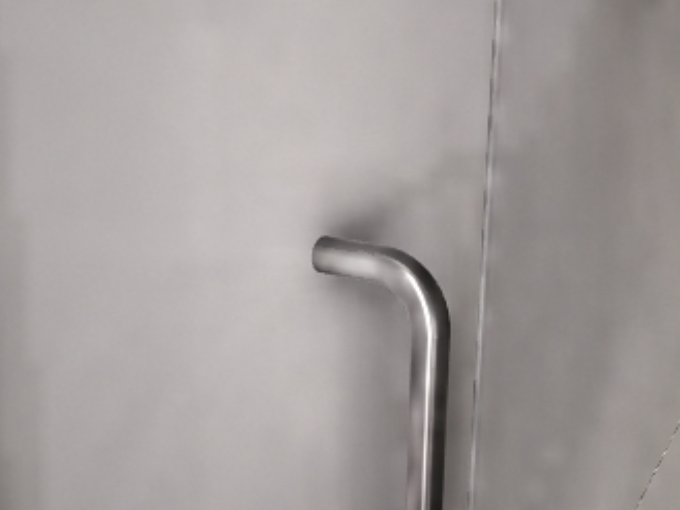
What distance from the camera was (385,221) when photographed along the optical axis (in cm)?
16.9

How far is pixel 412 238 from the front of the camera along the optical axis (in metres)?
0.180

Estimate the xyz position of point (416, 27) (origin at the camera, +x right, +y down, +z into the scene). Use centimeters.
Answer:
(1.8, -5.2, 16.8)

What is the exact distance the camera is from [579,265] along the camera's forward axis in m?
0.302

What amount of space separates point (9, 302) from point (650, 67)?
0.338 metres

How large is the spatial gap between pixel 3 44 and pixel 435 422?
3.68 inches

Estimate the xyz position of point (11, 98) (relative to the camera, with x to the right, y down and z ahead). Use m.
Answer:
(-0.039, -0.019, 0.094)

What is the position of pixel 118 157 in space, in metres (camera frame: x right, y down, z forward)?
(-0.031, -0.014, 0.108)

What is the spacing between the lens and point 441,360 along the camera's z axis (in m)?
0.137

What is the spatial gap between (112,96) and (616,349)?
0.338 m

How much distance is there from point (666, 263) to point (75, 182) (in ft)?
1.456

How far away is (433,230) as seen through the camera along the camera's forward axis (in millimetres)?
188

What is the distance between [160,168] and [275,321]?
0.040m

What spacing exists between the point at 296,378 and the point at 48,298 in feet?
0.193

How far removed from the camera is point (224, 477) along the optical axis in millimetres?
136

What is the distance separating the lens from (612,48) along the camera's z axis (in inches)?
11.69

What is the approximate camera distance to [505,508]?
0.874 feet

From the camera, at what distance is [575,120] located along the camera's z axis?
270mm

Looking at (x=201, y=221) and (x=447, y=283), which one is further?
(x=447, y=283)
